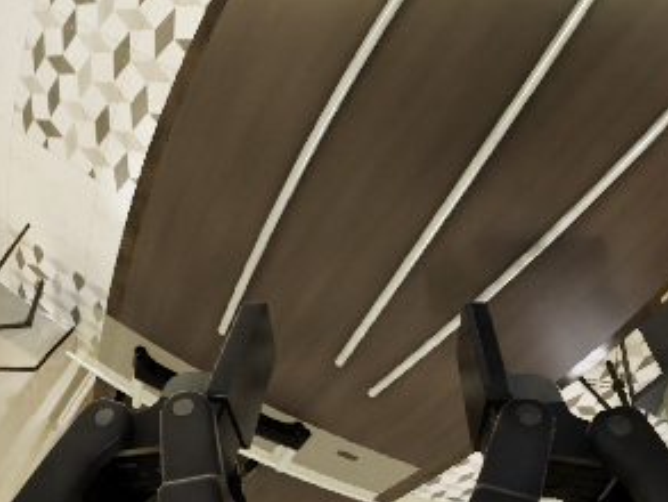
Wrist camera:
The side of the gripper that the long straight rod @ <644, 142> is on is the right.
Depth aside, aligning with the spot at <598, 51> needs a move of 187 mm to the right and 80 mm up.
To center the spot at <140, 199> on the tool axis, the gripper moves 268 mm to the left and 70 mm down.
